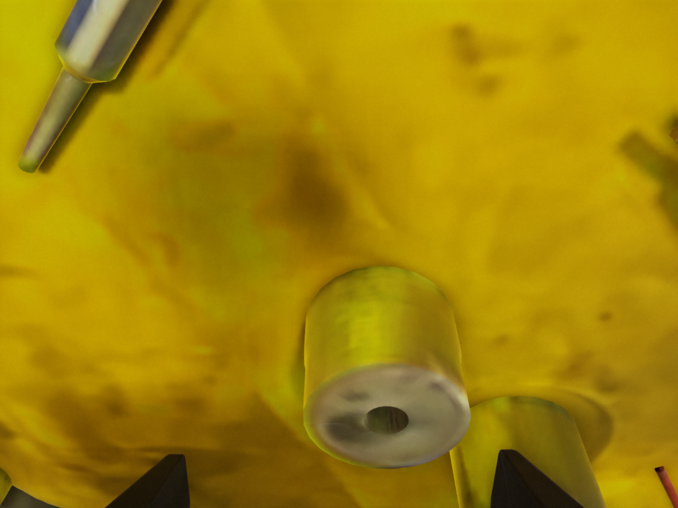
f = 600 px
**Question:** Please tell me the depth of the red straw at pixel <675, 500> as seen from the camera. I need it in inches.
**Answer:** 6 inches

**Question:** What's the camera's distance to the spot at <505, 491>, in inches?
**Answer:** 4 inches

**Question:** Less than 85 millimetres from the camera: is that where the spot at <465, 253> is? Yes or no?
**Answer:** no

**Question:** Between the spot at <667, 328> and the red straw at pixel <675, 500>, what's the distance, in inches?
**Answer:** 3 inches

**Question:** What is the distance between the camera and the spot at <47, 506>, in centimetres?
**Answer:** 19 centimetres

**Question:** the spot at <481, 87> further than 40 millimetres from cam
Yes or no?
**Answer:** yes

